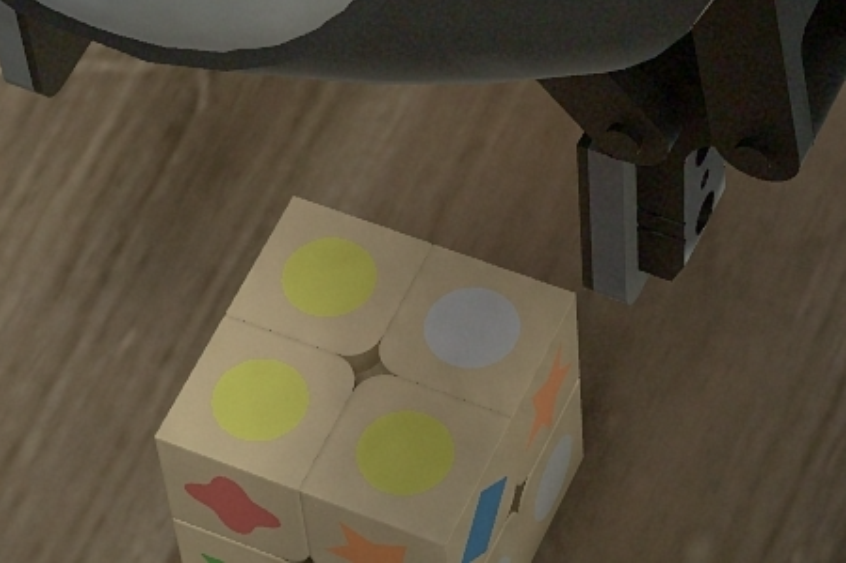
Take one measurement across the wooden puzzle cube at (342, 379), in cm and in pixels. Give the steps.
Real span ≈ 6.4 cm
Edge pixels: (188, 379), (580, 379)
Apparent span = 580 − 188 = 392 px
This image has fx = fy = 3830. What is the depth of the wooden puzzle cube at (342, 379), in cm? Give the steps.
Distance = focal length × real span / apparent span = 3830 × 6.4 / 392 = 62.5 cm
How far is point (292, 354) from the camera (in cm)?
59.3
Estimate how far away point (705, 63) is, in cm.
47.2
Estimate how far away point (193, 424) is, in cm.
58.7
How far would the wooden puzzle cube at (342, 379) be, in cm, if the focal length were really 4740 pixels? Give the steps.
Distance = focal length × real span / apparent span = 4740 × 6.4 / 392 = 77.4 cm
